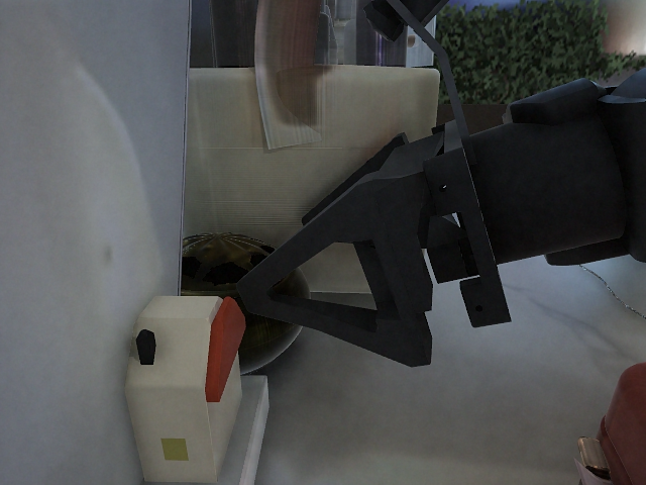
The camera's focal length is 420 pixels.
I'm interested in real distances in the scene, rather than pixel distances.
The straight-line distance between the spot at <167, 68> and the spot at <191, 217> is 131 millimeters.
The straight-line distance between the spot at <346, 111> and the spot at <237, 77> is 66 millimeters.
The straight-line distance between the spot at <536, 192> and the spot at <319, 191> is 138 millimeters.
The distance between the camera and the spot at <167, 68> comes out to 160 millimeters.
